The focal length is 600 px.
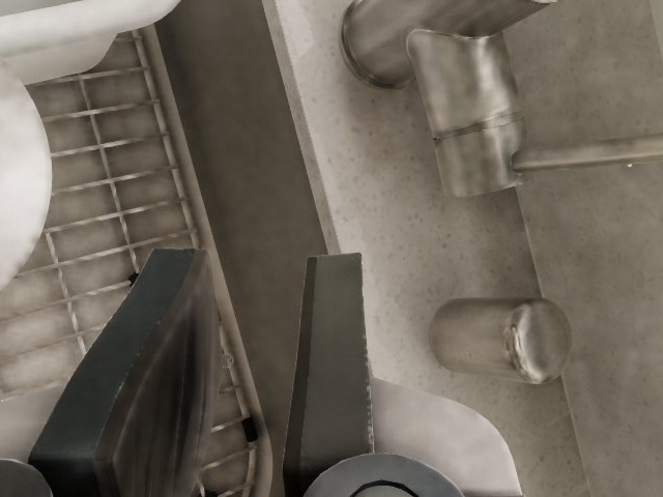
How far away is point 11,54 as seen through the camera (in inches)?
11.59

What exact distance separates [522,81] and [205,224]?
0.278 meters

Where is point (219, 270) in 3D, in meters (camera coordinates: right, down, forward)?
(-0.093, 0.019, 0.504)

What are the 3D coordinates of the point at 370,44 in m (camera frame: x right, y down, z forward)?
(0.019, -0.101, 0.298)

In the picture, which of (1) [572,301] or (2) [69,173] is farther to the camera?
(2) [69,173]

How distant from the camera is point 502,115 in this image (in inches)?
10.34

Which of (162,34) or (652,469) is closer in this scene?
(652,469)

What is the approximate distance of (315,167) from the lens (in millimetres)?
315

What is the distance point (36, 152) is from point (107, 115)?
0.437 meters

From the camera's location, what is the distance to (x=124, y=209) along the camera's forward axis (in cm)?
49.9

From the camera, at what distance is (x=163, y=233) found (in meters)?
0.508

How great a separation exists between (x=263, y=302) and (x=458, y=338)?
186 mm

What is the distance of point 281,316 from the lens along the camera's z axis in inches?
16.76

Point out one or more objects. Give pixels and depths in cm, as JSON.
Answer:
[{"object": "metal sink grid", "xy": [147, 72], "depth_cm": 49.0}]

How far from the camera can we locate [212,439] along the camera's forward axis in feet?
1.697

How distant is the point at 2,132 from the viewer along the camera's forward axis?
0.088 metres

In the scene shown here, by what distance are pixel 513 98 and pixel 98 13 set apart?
0.205 meters

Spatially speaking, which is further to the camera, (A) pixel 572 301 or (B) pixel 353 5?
(A) pixel 572 301
